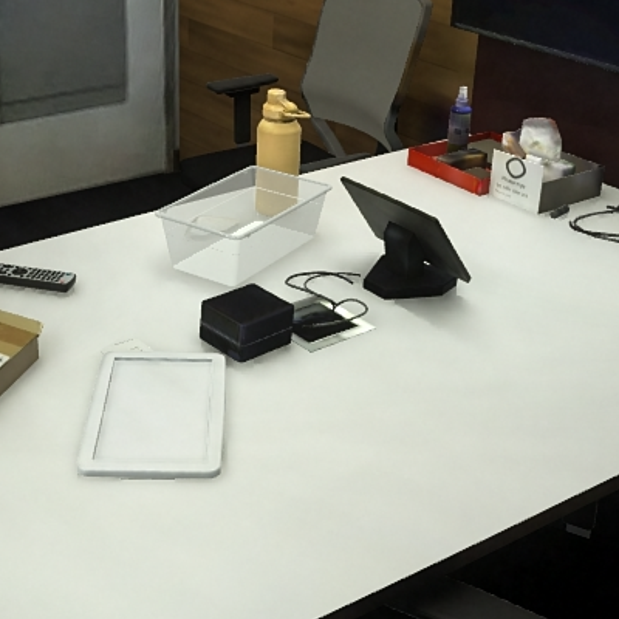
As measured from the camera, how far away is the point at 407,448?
1.657 metres

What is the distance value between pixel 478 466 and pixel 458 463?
28 mm

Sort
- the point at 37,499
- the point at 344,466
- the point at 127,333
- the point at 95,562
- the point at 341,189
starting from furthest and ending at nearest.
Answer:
the point at 341,189, the point at 127,333, the point at 344,466, the point at 37,499, the point at 95,562

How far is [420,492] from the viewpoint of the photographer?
1562 millimetres

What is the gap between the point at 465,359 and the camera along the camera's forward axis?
6.223 ft

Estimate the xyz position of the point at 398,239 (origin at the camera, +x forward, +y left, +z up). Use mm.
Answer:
(2078, -163, 129)

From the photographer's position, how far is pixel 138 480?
155.4 centimetres

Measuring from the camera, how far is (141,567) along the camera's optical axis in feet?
4.584

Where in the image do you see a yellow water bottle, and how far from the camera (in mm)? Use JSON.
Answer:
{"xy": [271, 152], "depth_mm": 2341}

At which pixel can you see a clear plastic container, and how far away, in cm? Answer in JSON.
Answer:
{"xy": [243, 245], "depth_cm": 205.8}

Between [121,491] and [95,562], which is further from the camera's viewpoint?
[121,491]

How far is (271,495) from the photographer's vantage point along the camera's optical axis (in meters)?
1.539

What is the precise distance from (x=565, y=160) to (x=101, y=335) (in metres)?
1.271

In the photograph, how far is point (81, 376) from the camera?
1.789 metres

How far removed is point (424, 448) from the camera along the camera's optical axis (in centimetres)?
165.9

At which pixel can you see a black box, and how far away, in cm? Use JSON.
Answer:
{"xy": [266, 321], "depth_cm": 184.7}

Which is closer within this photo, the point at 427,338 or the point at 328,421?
the point at 328,421

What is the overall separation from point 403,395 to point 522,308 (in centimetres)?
39.9

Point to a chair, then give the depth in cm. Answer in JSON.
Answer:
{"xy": [305, 166], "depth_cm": 309.8}

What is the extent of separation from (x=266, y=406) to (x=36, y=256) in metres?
0.691

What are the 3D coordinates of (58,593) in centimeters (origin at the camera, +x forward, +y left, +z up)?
(134.8, 29.7, -33.5)

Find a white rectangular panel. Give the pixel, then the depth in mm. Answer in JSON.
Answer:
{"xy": [161, 396], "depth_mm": 1737}
